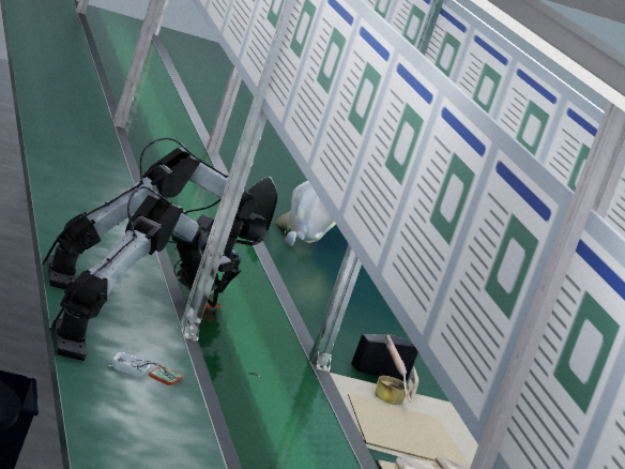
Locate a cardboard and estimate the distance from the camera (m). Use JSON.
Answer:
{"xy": [392, 437], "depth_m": 4.257}

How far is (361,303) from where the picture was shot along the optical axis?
5258 millimetres

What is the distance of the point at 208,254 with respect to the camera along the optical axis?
14.539ft

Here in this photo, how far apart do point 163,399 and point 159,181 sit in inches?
30.45

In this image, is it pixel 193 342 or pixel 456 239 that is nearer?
pixel 456 239

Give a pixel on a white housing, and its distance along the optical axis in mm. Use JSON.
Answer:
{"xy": [136, 372], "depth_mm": 4076}

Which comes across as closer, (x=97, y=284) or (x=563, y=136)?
(x=563, y=136)

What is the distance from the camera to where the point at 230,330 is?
4.636 m

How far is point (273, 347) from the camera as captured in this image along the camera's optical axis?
4.617 meters

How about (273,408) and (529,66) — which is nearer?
(529,66)

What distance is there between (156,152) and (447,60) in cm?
215.4

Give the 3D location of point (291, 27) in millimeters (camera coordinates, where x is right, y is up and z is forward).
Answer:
(-50, 494, 4244)

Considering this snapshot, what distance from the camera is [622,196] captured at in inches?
123.46

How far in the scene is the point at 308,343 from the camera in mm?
4736

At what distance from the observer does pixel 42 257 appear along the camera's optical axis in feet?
15.370

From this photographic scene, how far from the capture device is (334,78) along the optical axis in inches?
148.46

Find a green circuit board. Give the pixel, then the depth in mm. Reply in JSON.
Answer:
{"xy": [164, 379], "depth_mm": 4107}

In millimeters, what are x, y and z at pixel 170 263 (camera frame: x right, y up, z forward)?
(-399, -83, 5000)

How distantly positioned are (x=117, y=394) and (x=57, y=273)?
677mm

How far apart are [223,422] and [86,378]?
323mm

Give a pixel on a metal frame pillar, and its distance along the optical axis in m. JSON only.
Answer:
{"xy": [229, 211], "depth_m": 4.418}
